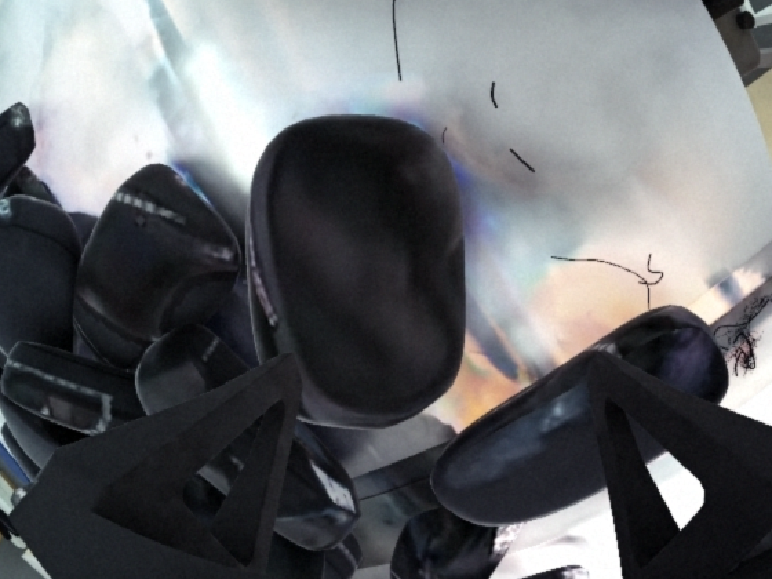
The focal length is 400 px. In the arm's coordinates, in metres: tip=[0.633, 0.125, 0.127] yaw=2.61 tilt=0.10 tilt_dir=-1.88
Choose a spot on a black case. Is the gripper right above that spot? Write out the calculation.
Black case: at (328, 224)
Going straight down, the gripper lands at: (447, 312)
Gap right in the picture ≈ -0.036 m
Gap up in the picture ≈ 0.039 m
Picture right, in the arm's axes = (cos(yaw), sin(yaw)) = (cos(2.61), sin(2.61)) = (-0.862, 0.507)
Picture up, in the arm's axes = (-sin(yaw), cos(yaw)) = (-0.507, -0.862)
Move = gap right × picture right + gap up × picture up = -0.036 × (-0.862, 0.507) + 0.039 × (-0.507, -0.862) = (0.011, -0.052) m
New position = tip + move = (0.633, 0.125) + (0.011, -0.052) = (0.644, 0.073) m
Length of the move = √(0.011² + (-0.052)²) = 0.053 m
Lined up (within 0.02 m)? 0.053 ≥ 0.02, so no
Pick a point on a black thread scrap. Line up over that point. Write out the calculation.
Black thread scrap: at (746, 360)
Going straight down, the gripper lands at: (447, 312)
Gap right in the picture ≈ 0.162 m
Gap up in the picture ≈ -0.043 m
Picture right, in the arm's axes = (cos(yaw), sin(yaw)) = (cos(2.61), sin(2.61)) = (-0.862, 0.507)
Picture up, in the arm's axes = (-sin(yaw), cos(yaw)) = (-0.507, -0.862)
Move = gap right × picture right + gap up × picture up = 0.162 × (-0.862, 0.507) + (-0.043) × (-0.507, -0.862) = (-0.118, 0.119) m
New position = tip + move = (0.633, 0.125) + (-0.118, 0.119) = (0.515, 0.244) m
Length of the move = √((-0.118)² + 0.119²) = 0.168 m
Already lined up (within 0.02 m)? 0.168 ≥ 0.02, so no
